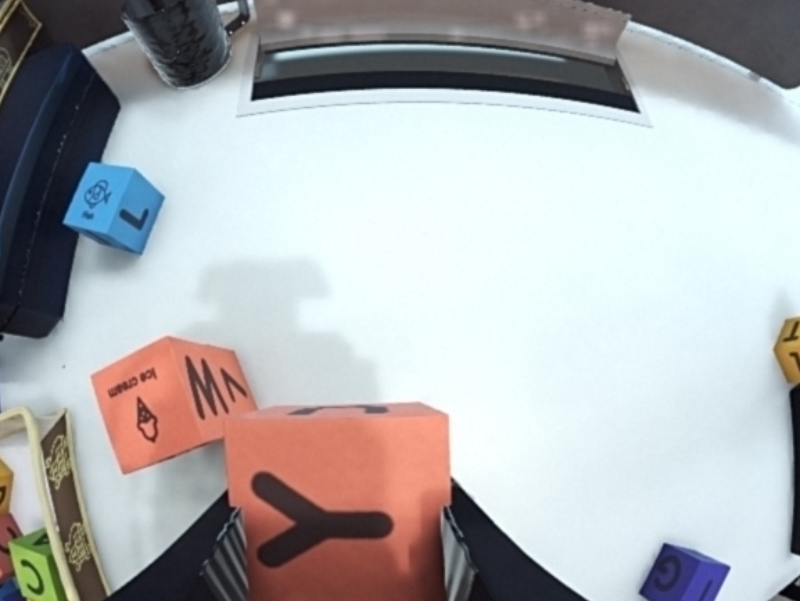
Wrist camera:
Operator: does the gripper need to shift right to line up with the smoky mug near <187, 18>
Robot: No
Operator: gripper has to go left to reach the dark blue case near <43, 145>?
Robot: Yes
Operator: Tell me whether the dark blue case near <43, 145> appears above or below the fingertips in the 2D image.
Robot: Above
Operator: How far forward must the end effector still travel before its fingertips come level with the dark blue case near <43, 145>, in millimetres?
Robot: 165 millimetres
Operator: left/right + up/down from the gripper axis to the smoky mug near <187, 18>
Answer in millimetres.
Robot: Left 126 millimetres, up 203 millimetres
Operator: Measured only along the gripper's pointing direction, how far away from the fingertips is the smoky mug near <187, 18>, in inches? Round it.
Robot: 8 inches
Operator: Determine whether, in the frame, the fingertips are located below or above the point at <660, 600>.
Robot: Above
